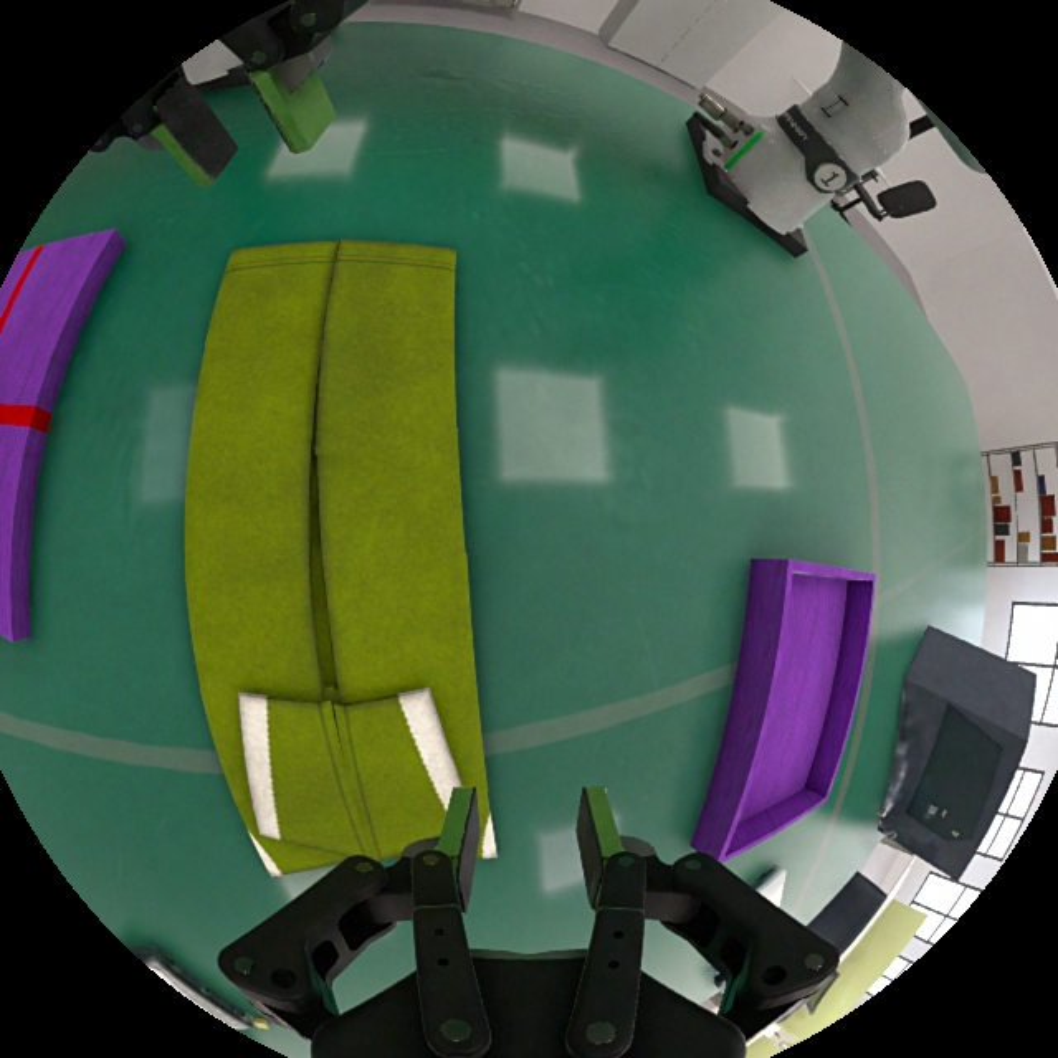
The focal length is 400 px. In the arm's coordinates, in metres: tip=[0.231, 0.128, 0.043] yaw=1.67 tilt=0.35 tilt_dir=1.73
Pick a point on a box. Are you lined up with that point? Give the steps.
Box: pixel (797, 652)
Spot straight below the gripper: (478, 724)
Gap right in the picture ≈ 0.308 m
Gap up in the picture ≈ -0.004 m
Picture right, in the arm's axes = (cos(yaw), sin(yaw)) = (cos(1.67), sin(1.67)) = (-0.099, 0.995)
Picture up, in the arm's axes = (-sin(yaw), cos(yaw)) = (-0.995, -0.099)
Move = gap right × picture right + gap up × picture up = 0.308 × (-0.099, 0.995) + (-0.004) × (-0.995, -0.099) = (-0.027, 0.307) m
New position = tip + move = (0.231, 0.128) + (-0.027, 0.307) = (0.204, 0.435) m
Length of the move = √((-0.027)² + 0.307²) = 0.308 m
Lined up (within 0.02 m)? 0.308 ≥ 0.02, so no
